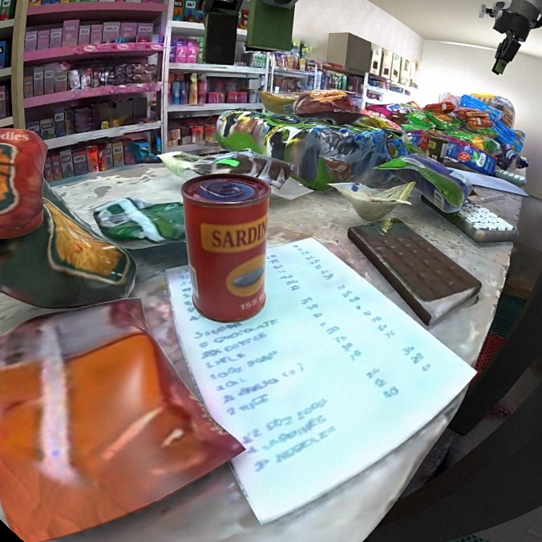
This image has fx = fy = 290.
* **the dark green noodle packet @ (x=87, y=260) depth (metres):** 0.182
* **distance between the dark green noodle packet @ (x=87, y=260) and the red can @ (x=232, y=221) (metres):** 0.116
* **camera range to the orange packet @ (x=139, y=434) (metres):** 0.112
* **the dark chocolate bar @ (x=386, y=246) vs the red can @ (x=232, y=221) farther:** dark chocolate bar
* **depth to pixel (x=249, y=40) (metres):** 0.105
